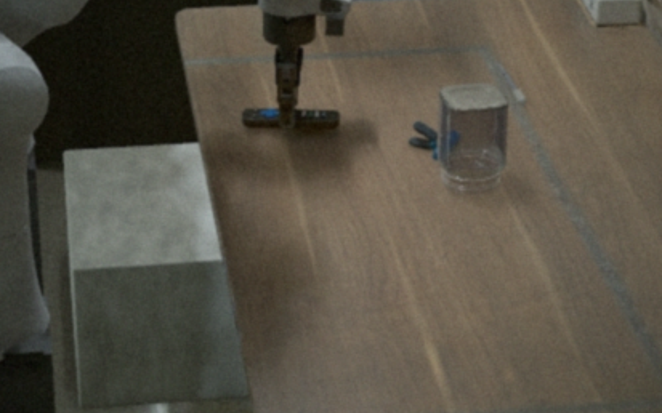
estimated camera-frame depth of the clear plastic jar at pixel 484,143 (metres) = 3.02
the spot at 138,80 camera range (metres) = 5.00
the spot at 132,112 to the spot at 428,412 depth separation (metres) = 2.46
